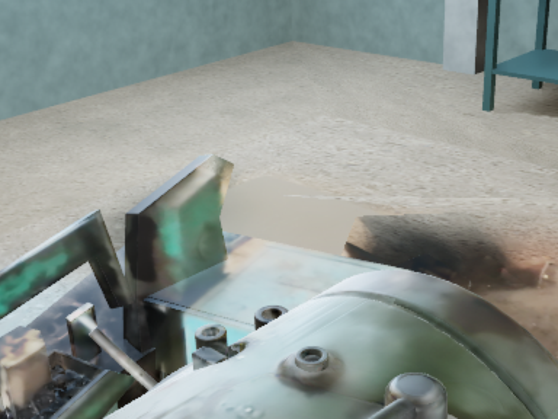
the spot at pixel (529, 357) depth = 31.0 centimeters
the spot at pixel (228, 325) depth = 195.5 centimeters
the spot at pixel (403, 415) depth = 22.6 centimeters
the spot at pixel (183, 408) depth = 27.4 centimeters
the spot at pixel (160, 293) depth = 209.9 centimeters
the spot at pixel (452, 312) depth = 32.0 centimeters
